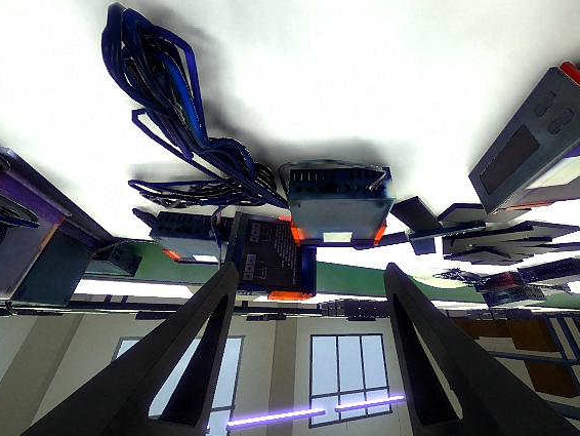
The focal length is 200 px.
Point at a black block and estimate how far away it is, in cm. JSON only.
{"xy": [494, 254], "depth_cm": 28.9}
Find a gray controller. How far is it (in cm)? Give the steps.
Location: (360, 207)
Opposite edges: (290, 208), (392, 207)
Size in the image = √((392 - 290)² + (208 - 207)²) = 102 px
True size ≈ 7.1 cm
Depth = focal length · true size / size in the image = 200 · 7.1 / 102 = 13.9 cm
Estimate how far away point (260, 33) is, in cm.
8.0
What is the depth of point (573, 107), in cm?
8.2
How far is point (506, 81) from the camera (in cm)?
9.5
